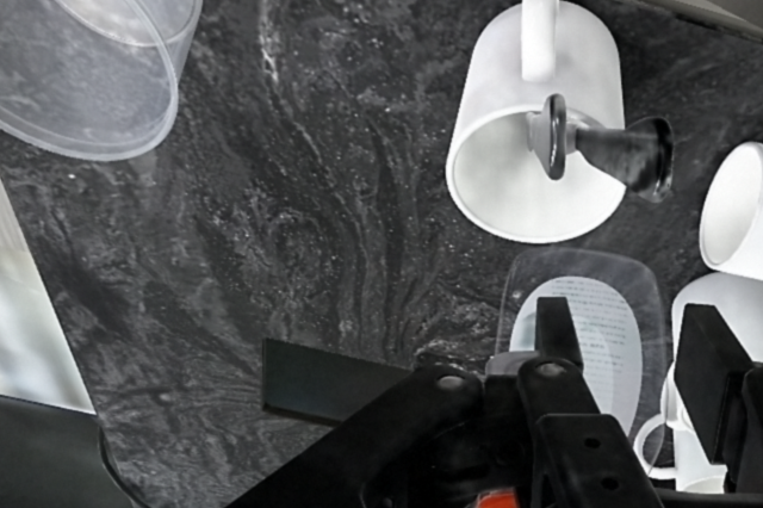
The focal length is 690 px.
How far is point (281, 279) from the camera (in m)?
0.53
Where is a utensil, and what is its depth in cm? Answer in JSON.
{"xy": [546, 141], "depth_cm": 17.0}
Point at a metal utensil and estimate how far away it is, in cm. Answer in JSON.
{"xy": [622, 158], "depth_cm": 19.2}
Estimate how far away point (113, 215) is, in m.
0.49
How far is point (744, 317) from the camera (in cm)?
42.8
